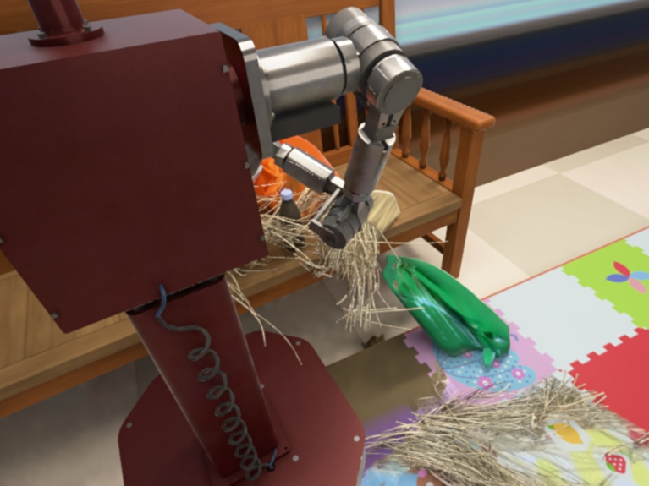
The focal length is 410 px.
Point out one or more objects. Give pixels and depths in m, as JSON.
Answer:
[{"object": "green bag", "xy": [453, 321], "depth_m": 1.367}]

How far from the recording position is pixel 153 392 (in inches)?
41.96

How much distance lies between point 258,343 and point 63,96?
2.939ft

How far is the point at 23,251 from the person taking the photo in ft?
1.380

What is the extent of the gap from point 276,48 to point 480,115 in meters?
0.993

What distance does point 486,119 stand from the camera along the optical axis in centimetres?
128.5

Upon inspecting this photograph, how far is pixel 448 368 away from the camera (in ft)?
4.636

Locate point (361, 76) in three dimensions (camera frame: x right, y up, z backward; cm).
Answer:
(5.1, 22.8, -55.6)

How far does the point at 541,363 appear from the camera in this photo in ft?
4.575

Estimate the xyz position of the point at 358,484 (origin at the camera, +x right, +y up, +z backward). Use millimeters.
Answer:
(79, -558, -937)

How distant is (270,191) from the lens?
145.8 cm

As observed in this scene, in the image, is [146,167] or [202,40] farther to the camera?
[146,167]

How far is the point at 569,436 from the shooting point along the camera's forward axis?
119.9cm

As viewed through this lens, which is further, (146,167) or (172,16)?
(172,16)

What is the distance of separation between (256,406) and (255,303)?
1.673ft

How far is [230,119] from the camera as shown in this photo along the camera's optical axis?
448 mm

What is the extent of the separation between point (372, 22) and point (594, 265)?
5.441 feet
